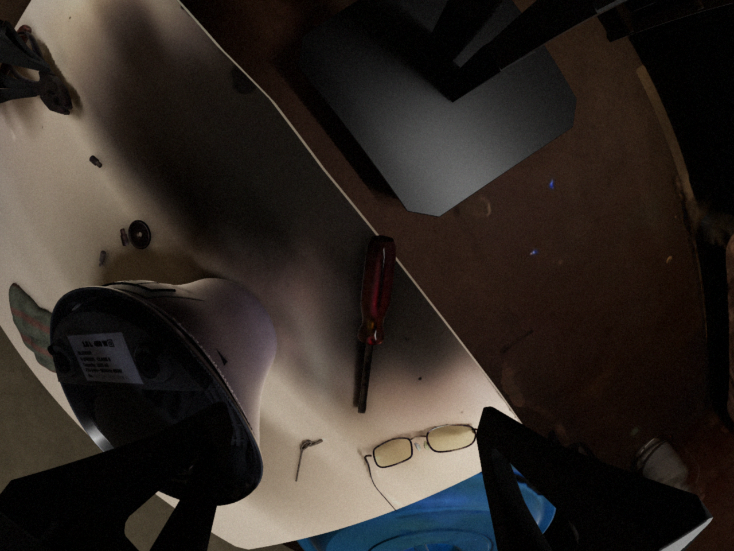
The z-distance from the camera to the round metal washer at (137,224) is 29cm.
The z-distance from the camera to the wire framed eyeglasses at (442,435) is 36cm.
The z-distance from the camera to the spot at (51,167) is 26cm.
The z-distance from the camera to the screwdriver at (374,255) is 27cm.
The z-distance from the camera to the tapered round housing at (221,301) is 25cm.
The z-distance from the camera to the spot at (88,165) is 27cm.
